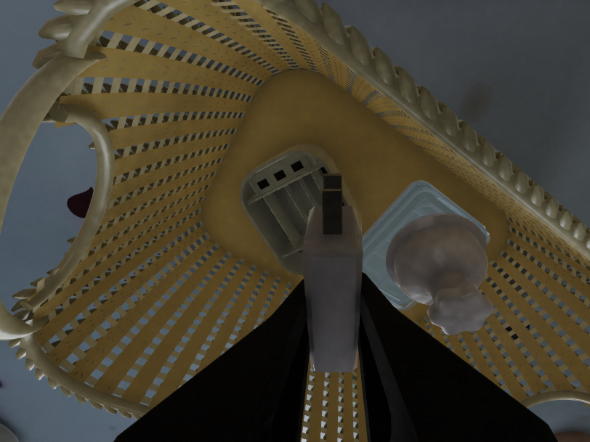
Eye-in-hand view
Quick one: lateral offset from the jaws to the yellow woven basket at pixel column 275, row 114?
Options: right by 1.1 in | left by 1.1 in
left by 1.1 in

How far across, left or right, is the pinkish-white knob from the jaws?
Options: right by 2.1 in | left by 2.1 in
right by 2.1 in

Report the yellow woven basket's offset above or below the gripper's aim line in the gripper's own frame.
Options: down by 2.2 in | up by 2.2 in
up by 2.2 in

